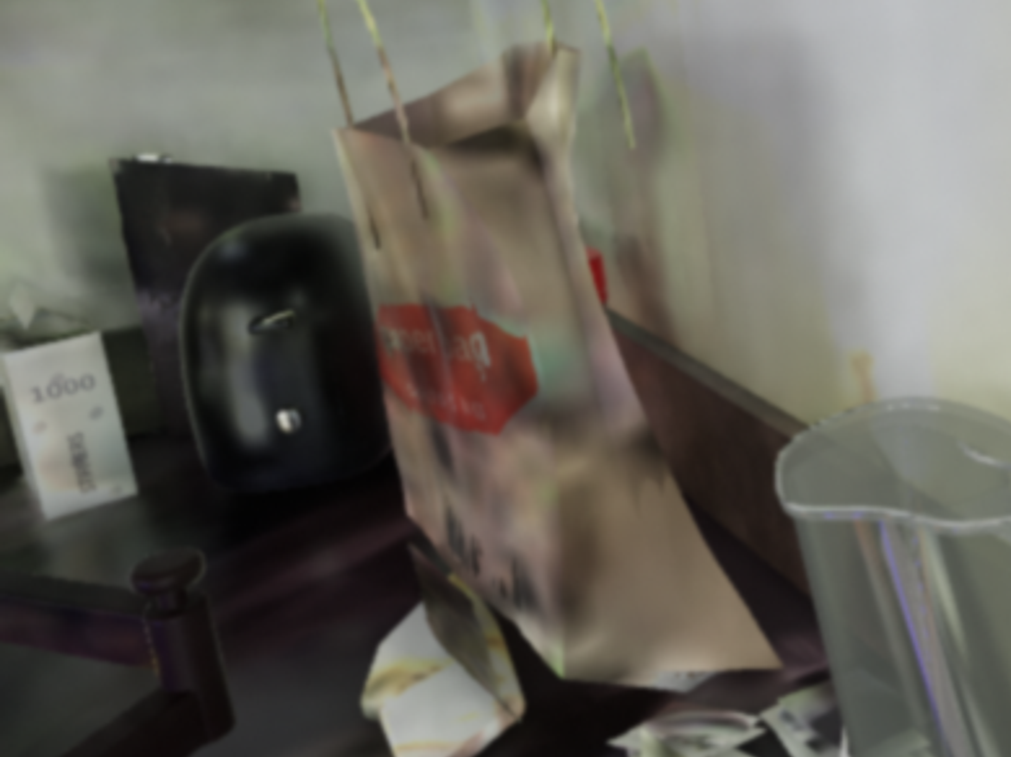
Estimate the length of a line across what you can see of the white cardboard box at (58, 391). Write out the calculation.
True span ≈ 19.3 cm
Edges: (33, 287), (86, 507)
Span in the image = √((86 - 33)² + (507 - 287)²) = 226 px
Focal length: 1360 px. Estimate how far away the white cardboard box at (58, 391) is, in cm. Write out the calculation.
Distance from the camera = focal length × true span / span in the image = 1360 × 19.3 / 226 = 116.1 cm
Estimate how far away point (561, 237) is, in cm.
63.3
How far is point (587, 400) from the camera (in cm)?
62.9
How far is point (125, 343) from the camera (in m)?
1.242
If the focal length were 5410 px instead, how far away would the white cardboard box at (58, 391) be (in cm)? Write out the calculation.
Distance from the camera = focal length × true span / span in the image = 5410 × 19.3 / 226 = 462.0 cm
